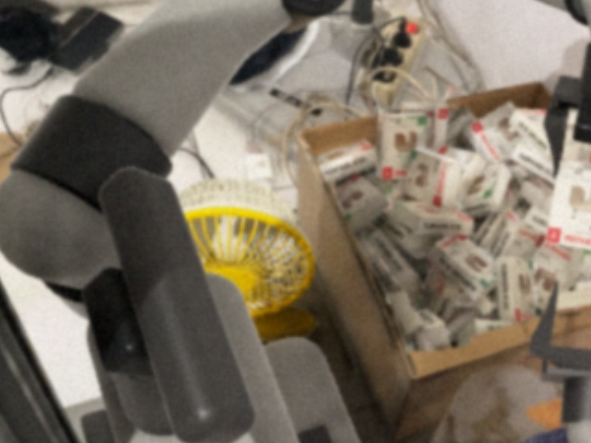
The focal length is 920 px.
Is the small white box at x=571, y=227 more remote from the camera than the spot at x=223, y=134? -> No
From the camera, how far is the black power bank at x=82, y=45 in inches? Leave out the unit. -> 65.1
Measure the black power bank at x=82, y=45 to the small white box at x=571, y=227, straight line. [inches] Leave out the unit. -> 39.2
